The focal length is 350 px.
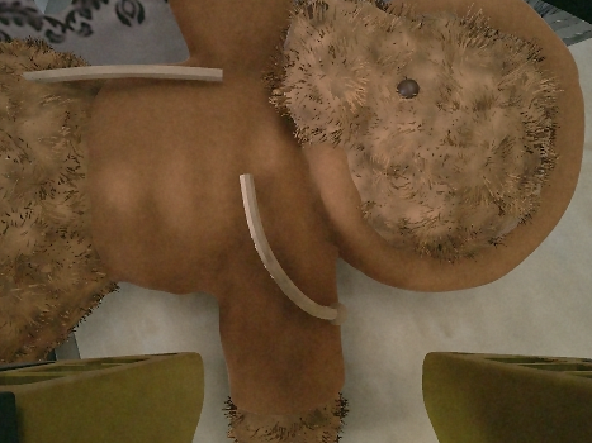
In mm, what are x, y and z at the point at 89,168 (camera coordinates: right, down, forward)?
(-64, -16, 109)

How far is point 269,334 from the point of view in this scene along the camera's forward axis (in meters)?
0.112

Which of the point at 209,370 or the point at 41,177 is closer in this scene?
the point at 41,177

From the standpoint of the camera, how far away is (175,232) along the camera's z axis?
10.8cm

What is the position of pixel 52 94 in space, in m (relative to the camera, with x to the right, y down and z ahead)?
(-0.078, -0.041, 0.113)

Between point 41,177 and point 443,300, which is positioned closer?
point 41,177

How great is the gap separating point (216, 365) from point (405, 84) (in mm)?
130

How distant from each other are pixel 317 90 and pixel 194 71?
1.80 inches

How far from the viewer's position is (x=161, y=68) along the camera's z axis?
11.2cm

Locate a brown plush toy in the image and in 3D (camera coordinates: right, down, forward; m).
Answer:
(159, 179), at (-0.042, -0.013, 0.106)

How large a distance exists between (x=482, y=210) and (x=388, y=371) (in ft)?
0.291

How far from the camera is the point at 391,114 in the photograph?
0.308ft

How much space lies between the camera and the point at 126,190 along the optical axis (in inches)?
4.12

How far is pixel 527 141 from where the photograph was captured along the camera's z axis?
9.3 cm

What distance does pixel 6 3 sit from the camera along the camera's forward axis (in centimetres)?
14.7

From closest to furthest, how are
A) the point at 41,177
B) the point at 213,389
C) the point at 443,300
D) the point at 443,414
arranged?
the point at 443,414
the point at 41,177
the point at 213,389
the point at 443,300

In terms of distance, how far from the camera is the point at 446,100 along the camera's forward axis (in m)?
0.089

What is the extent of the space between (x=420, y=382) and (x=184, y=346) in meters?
0.105
